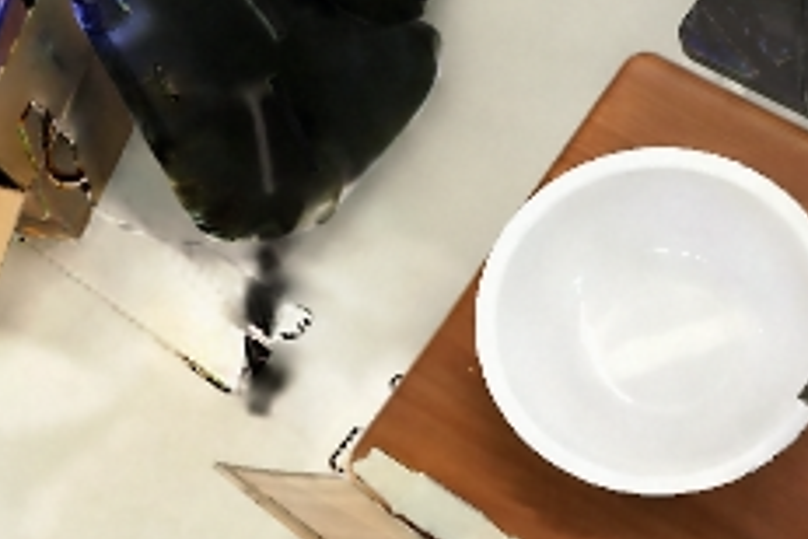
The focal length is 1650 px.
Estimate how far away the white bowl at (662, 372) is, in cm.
99.2
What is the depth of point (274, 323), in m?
1.954
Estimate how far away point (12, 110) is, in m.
1.886
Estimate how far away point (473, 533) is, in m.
1.002
